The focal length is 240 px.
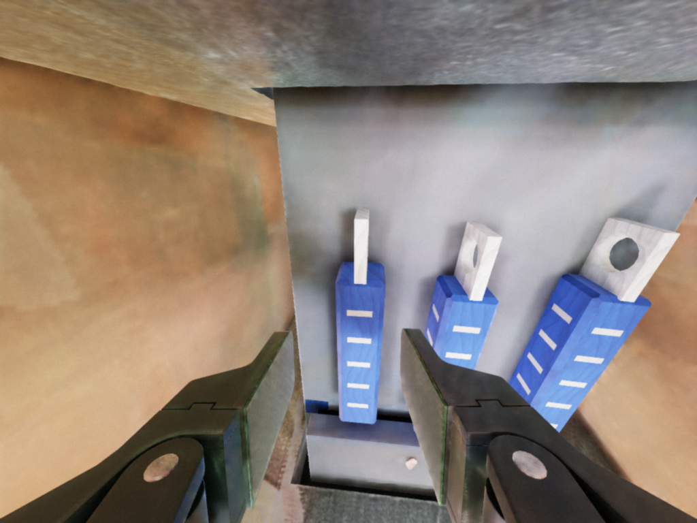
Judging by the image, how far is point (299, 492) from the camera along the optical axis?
0.150m

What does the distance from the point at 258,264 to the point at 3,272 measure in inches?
5.96

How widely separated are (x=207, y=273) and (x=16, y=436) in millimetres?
91

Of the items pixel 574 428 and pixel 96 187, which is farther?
pixel 574 428

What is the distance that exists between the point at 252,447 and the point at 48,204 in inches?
3.81

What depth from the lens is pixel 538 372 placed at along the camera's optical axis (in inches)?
4.54

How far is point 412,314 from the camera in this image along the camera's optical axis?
126 millimetres

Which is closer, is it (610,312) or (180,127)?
(610,312)

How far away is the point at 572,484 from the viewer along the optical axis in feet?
0.102

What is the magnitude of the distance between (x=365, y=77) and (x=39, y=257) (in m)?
0.113

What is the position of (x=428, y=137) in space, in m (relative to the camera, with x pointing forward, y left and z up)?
(0.093, -0.031, 0.048)

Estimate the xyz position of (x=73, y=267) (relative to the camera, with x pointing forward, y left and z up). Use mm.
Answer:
(83, 95, -2)

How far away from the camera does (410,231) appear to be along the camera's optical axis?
0.108m

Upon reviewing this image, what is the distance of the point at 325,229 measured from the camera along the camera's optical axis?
0.112 meters

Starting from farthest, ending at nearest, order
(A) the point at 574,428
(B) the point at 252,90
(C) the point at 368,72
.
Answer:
(A) the point at 574,428, (B) the point at 252,90, (C) the point at 368,72

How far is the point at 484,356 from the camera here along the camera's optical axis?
0.133 meters

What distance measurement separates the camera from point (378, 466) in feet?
0.485

